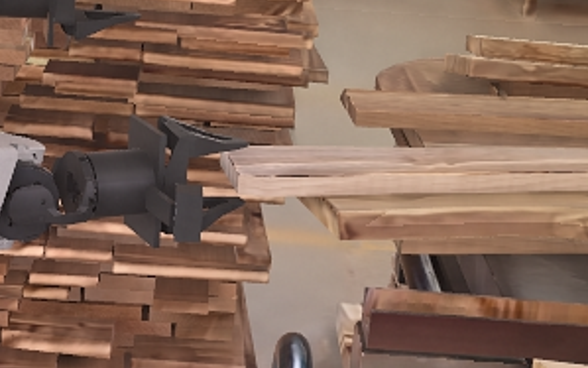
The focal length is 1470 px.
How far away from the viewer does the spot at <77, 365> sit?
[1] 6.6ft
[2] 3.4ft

1

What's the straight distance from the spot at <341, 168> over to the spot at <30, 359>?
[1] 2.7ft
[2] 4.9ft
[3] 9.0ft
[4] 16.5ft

1

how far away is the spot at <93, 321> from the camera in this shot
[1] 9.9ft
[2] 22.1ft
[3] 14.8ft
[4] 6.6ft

4

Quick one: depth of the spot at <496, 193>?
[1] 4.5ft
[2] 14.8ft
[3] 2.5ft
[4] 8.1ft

1

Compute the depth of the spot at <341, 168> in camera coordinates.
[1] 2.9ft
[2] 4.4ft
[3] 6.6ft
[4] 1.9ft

2

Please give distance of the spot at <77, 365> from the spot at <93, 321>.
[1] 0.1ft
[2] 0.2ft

2

